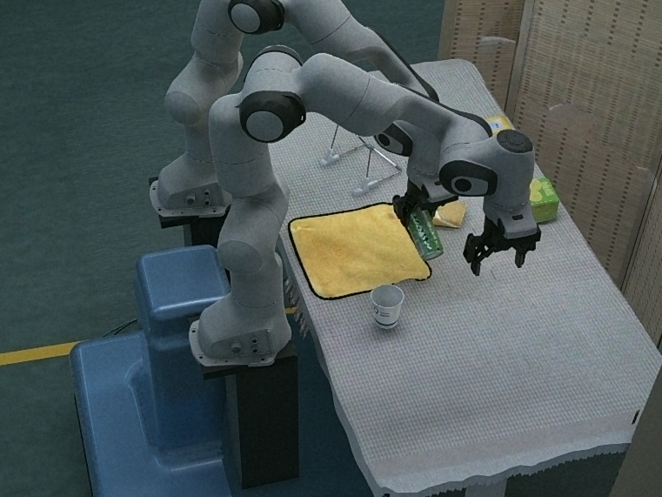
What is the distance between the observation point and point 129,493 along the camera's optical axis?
310.8cm

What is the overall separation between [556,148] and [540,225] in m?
0.59

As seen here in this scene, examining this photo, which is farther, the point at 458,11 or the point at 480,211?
the point at 458,11

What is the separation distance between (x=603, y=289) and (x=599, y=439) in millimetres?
443

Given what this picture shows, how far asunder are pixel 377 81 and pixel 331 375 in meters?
0.72

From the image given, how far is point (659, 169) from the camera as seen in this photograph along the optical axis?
3.52 meters

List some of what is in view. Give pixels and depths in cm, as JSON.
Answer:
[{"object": "green can", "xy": [421, 236], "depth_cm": 296.2}, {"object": "wire rack", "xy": [366, 187], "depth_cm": 323.4}, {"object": "white cup", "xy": [388, 305], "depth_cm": 292.6}]

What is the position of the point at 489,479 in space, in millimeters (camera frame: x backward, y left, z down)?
(-2620, -319, 464)

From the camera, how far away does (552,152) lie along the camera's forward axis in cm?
370.3

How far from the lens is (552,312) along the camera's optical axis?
2.95 meters

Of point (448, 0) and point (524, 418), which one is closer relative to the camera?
point (524, 418)

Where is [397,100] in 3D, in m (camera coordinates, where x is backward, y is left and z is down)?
(-2.407, -0.124, -0.274)

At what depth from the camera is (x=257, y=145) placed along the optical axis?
2.47 meters

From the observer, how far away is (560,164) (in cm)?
371.1

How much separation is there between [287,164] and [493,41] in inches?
36.66

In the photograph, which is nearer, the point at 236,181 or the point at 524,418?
the point at 236,181

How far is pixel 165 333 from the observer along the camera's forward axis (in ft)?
9.62

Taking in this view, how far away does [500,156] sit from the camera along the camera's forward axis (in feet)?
7.93
